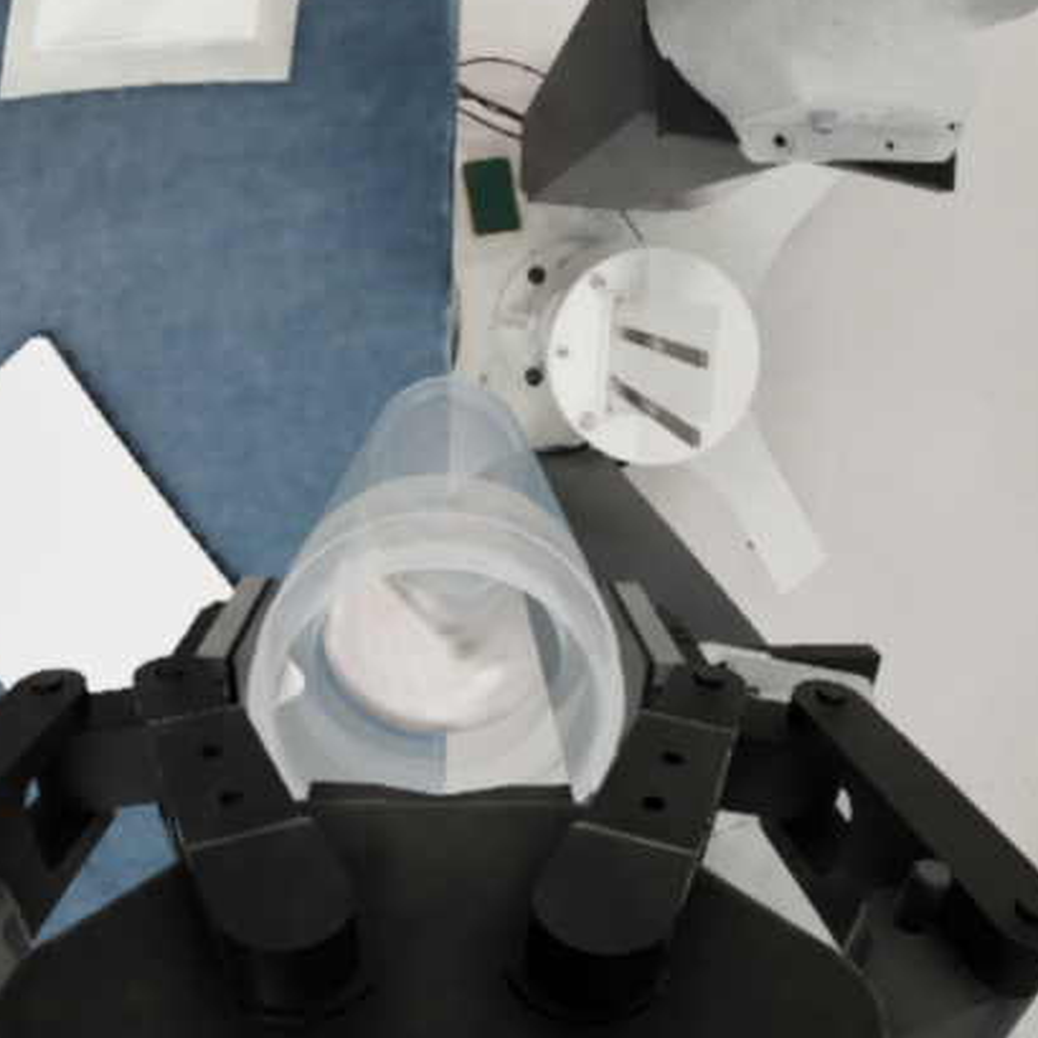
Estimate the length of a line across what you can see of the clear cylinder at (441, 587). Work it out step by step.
Actual size ≈ 5.1 cm
Edges: (281, 586), (598, 589)
Size in the image = √((598 - 281)² + (589 - 586)²) = 317 px
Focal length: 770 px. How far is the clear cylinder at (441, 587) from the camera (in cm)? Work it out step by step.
Depth = focal length × actual size / size in the image = 770 × 5.1 / 317 = 12.4 cm
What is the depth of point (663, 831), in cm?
7.1
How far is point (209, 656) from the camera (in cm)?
11.6
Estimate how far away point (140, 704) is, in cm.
10.0
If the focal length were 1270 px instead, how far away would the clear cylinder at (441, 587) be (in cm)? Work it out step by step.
Depth = focal length × actual size / size in the image = 1270 × 5.1 / 317 = 20.4 cm
